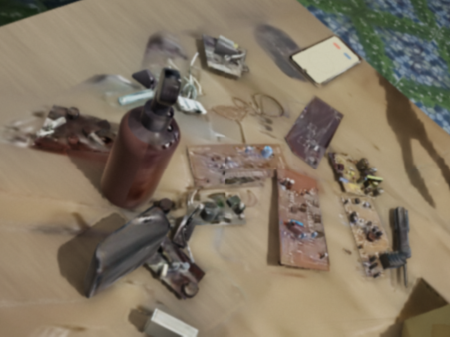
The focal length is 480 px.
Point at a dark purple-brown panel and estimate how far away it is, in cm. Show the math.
Position in the image: (308, 124)
Edge pixels: (297, 119), (330, 142)
Apparent size = √((330 - 297)² + (142 - 119)²) = 40 px
Physical size ≈ 6.4 cm
Depth = focal length × physical size / apparent size = 480 × 6.4 / 40 = 76.8 cm
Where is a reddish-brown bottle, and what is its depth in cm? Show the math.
Position in the image: (136, 158)
Edge pixels: (111, 148), (165, 170)
Apparent size = √((165 - 111)² + (170 - 148)²) = 58 px
Physical size ≈ 5.9 cm
Depth = focal length × physical size / apparent size = 480 × 5.9 / 58 = 48.8 cm
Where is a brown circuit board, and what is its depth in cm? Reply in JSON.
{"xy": [254, 165], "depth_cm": 66.6}
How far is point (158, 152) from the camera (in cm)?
46.6
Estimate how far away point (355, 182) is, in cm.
72.9
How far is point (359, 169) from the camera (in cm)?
74.7
